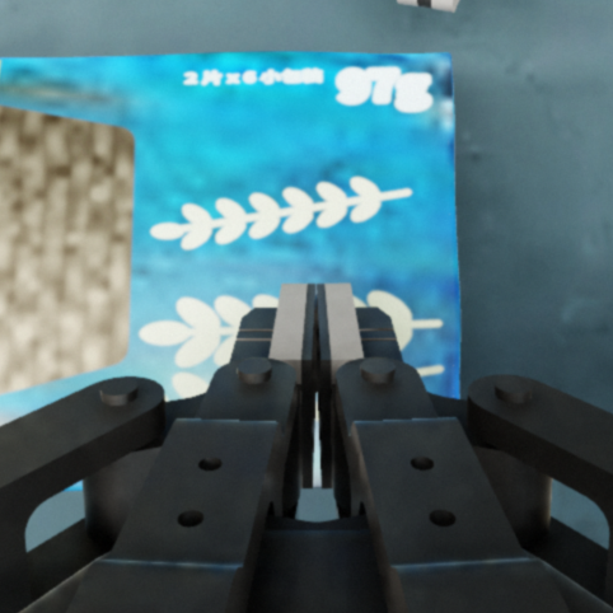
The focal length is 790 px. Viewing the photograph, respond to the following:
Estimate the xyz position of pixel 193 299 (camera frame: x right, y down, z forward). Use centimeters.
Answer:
(-2.5, -0.2, 17.8)

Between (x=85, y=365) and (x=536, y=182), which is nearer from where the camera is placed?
(x=85, y=365)

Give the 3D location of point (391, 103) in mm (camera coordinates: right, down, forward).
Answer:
(20, -47, 178)

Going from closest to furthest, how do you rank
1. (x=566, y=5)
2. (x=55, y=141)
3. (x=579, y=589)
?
(x=579, y=589), (x=55, y=141), (x=566, y=5)

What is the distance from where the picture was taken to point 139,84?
17.8cm

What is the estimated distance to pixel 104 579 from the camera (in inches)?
2.68

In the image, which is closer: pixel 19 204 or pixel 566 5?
pixel 19 204

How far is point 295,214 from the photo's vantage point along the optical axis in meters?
0.178

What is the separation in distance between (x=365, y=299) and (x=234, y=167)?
0.138ft

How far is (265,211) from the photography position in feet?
0.585

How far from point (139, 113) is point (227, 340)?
2.18 inches

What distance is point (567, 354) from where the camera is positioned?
0.229 meters

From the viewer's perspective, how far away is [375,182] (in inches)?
7.01

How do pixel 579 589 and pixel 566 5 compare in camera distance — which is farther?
pixel 566 5

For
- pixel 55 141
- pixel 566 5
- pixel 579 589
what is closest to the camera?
pixel 579 589

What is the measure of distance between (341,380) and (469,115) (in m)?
0.139

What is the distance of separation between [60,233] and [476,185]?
0.386 ft

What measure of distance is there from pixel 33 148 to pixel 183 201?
37 mm

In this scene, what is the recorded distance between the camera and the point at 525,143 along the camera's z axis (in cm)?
22.9

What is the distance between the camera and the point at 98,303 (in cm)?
17.9

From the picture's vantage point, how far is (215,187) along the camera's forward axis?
0.178m

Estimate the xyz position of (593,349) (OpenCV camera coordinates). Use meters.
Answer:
(0.081, 0.011, 0.229)

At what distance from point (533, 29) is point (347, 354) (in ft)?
0.492
